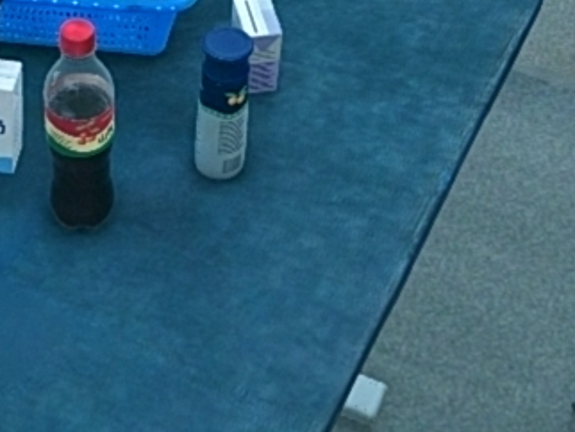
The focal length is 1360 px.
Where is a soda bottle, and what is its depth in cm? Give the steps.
Pixel: (83, 115)
Edges: (46, 137), (114, 136)
Size in the image = sqrt((114 - 46)^2 + (137 - 136)^2) = 68 px
Actual size: about 6.1 cm
Depth = focal length * actual size / size in the image = 1360 * 6.1 / 68 = 122.0 cm
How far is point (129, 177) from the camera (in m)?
1.393
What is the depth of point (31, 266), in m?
1.295
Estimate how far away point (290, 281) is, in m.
1.326
